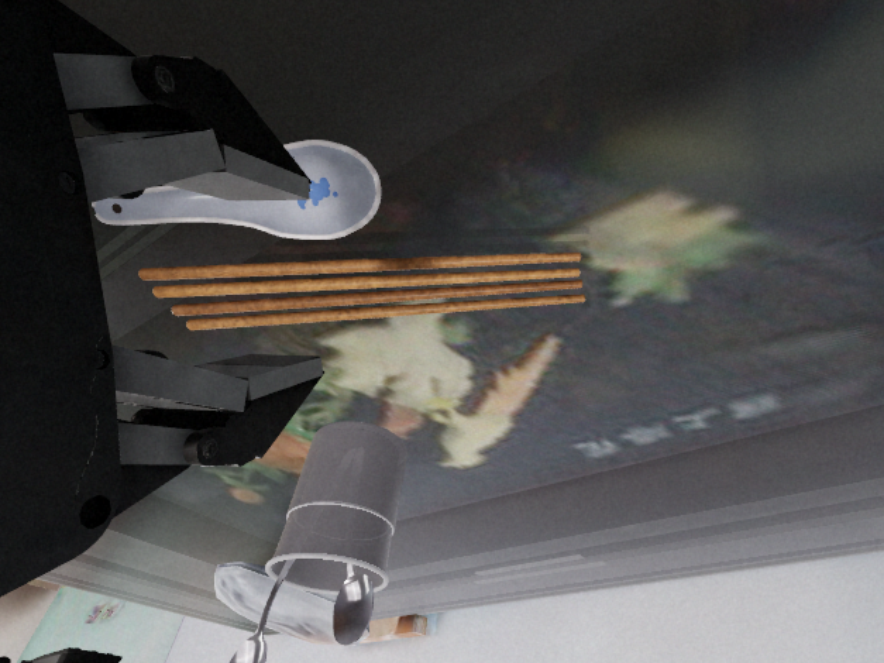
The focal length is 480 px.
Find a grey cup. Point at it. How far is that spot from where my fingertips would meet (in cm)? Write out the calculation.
Where the fingertips would meet: pixel (279, 279), depth ≈ 15.6 cm
Grey cup: pixel (351, 454), depth ≈ 35.0 cm
Forward = object depth - fingertip depth = 35.0 - 15.6 = 19.4 cm
Right of the fingertips ≈ -4.1 cm
Down from the fingertips ≈ 8.5 cm
Distance = √(forward² + right² + down²) = √(19.4² + (-4.1)² + 8.5²) = 21.6 cm
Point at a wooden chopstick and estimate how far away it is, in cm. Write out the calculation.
Location: (418, 261)
Edge pixels: (138, 274), (580, 256)
Size in pixels = √((580 - 138)² + (274 - 256)²) = 442 px
Actual size ≈ 23.8 cm
Distance from the camera = focal length · actual size / size in pixels = 480 · 23.8 / 442 = 25.8 cm
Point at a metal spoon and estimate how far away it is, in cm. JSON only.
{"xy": [360, 604], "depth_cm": 30.4}
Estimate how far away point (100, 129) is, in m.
0.107
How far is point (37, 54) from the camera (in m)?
0.060
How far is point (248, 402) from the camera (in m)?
0.124
